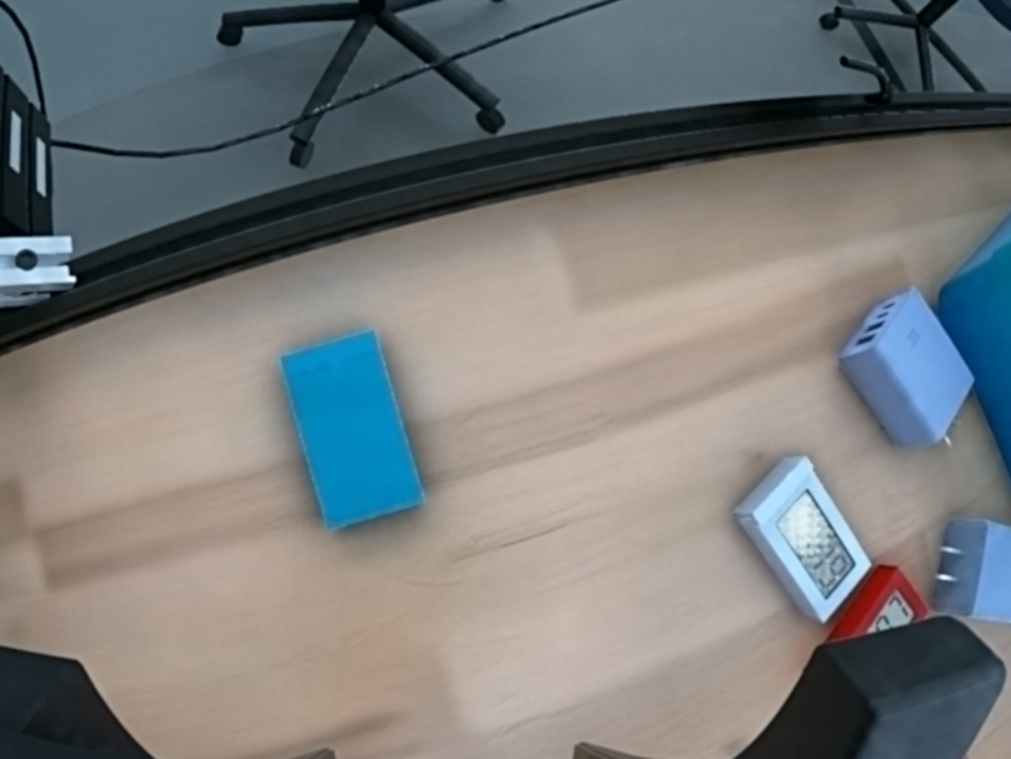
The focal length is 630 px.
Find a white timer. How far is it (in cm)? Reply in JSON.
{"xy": [782, 528], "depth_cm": 21.7}
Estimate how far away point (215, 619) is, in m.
0.207
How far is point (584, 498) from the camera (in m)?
0.226
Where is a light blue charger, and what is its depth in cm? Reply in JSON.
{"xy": [929, 399], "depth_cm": 21.5}
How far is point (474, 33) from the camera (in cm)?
120.1
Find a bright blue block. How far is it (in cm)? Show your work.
Pixel: (355, 444)
Opposite edges: (325, 342), (376, 516)
Apparent span = sqrt((376 - 325)^2 + (516 - 342)^2) = 181 px
Real span ≈ 6.0 cm
Distance = focal length * real span / apparent span = 630 * 6.0 / 181 = 20.9 cm
